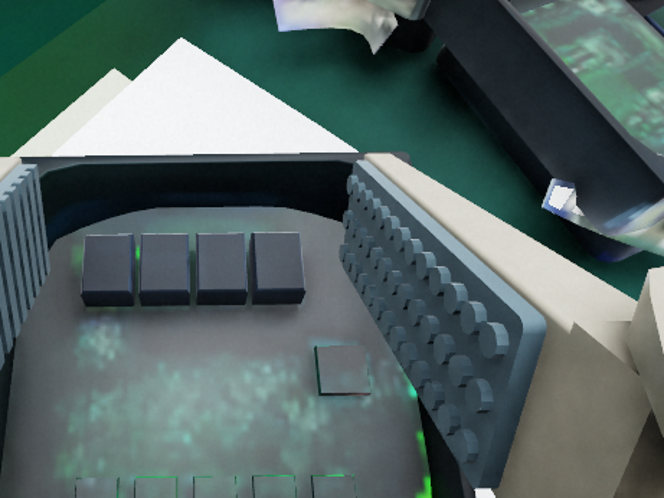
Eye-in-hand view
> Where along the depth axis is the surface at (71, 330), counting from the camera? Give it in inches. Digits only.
4.4
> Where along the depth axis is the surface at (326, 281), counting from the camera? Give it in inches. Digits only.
5.1
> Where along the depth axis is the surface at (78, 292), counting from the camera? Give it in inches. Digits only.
4.5
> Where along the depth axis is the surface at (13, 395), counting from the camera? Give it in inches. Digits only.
4.0
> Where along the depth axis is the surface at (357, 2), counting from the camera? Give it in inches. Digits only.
7.9
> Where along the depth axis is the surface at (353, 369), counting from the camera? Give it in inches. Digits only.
4.7
